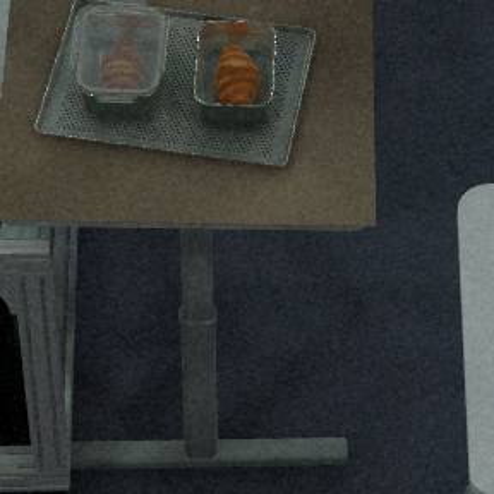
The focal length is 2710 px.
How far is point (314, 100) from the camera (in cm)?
440.8
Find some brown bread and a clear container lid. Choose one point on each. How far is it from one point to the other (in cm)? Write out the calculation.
Brown bread: at (235, 76), depth: about 436.4 cm
Clear container lid: at (132, 69), depth: about 433.1 cm
Gap in the image plane: about 16.2 cm
Depth gap = 436.4 - 433.1 = 3.3 cm
Distance = sqrt(gap in the image plane^2 + depth gap^2) = sqrt(16.2^2 + 3.3^2) = 16.5 cm
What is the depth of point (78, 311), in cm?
522.3
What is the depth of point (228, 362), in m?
5.164
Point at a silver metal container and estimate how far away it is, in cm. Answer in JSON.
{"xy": [144, 105], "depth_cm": 433.2}
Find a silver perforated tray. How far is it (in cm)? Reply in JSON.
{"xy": [57, 98], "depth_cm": 437.6}
